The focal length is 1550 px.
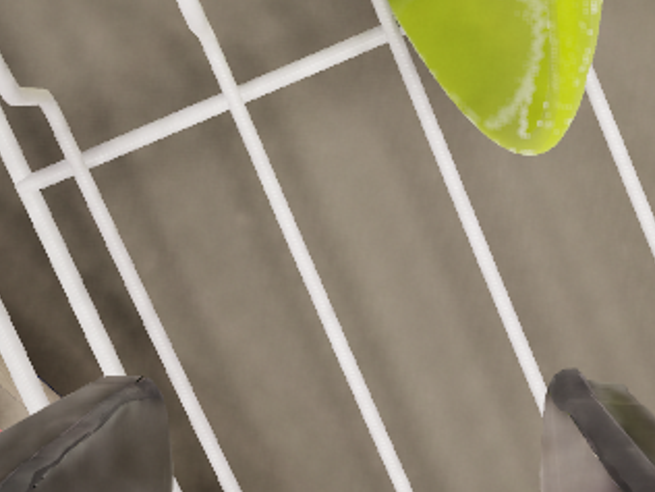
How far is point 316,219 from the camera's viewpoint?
0.308 meters

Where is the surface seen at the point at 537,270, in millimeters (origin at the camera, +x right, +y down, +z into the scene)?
(42, 5, 307)

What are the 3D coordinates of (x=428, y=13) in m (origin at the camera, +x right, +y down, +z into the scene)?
(0.017, -0.040, 0.262)

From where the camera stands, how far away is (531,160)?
0.991ft

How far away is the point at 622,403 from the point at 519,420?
203 mm

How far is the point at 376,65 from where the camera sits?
0.301 meters

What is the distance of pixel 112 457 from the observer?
0.109m

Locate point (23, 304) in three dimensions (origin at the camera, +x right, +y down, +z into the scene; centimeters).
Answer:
(-6.1, 1.2, 31.7)

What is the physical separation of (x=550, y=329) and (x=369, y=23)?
7.1cm

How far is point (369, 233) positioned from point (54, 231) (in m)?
0.062

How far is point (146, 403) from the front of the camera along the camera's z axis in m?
0.119

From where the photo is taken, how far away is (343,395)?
31.6cm

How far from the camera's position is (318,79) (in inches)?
11.91

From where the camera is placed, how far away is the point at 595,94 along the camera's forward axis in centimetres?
26.9

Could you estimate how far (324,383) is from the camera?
316 mm

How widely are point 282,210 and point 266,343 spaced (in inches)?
1.81

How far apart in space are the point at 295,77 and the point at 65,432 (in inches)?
6.97
